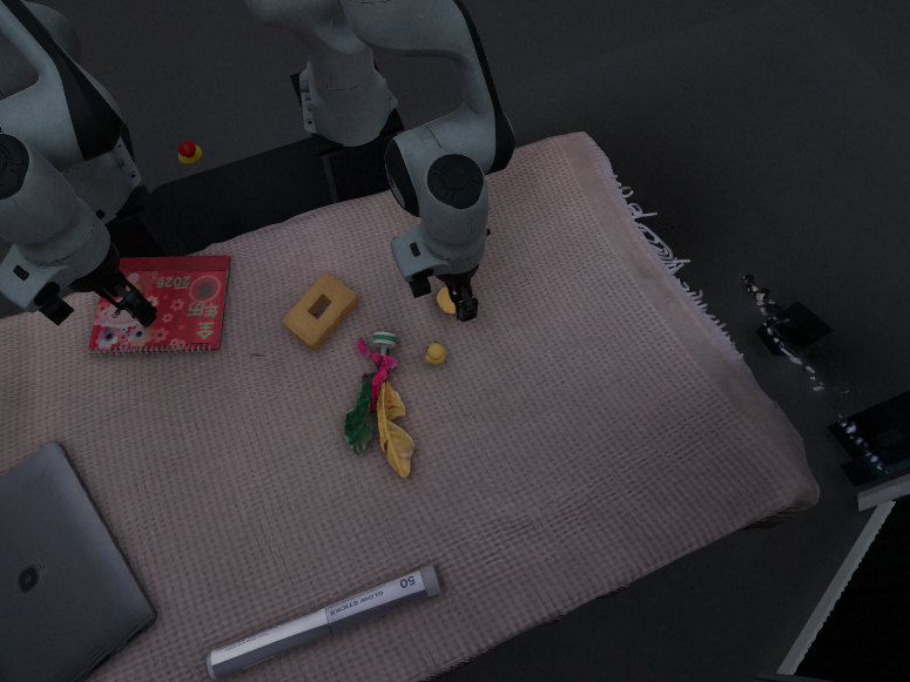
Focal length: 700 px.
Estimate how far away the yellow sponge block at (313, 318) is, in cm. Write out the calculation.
Actual size ≈ 11.7 cm
Endpoints: (297, 337), (344, 284)
Size in pixels = √((344 - 297)² + (337 - 284)²) = 71 px
Distance from the camera = focal length × actual size / size in pixels = 700 × 11.7 / 71 = 115.4 cm
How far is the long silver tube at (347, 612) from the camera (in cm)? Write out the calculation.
Actual size ≈ 31.9 cm
Endpoints: (205, 669), (438, 577)
Size in pixels = √((438 - 205)² + (669 - 577)²) = 251 px
Distance from the camera = focal length × actual size / size in pixels = 700 × 31.9 / 251 = 89.0 cm
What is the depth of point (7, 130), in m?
0.744
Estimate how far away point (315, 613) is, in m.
0.933
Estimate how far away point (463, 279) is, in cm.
101.6
